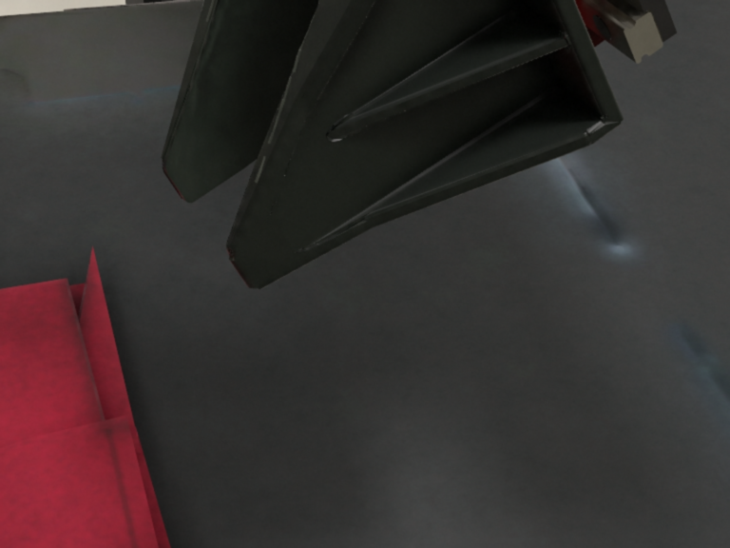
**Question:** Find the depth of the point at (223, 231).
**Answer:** 0.599 m

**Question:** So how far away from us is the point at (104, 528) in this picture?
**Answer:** 0.458 m

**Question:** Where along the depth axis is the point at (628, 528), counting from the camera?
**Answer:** 0.499 m

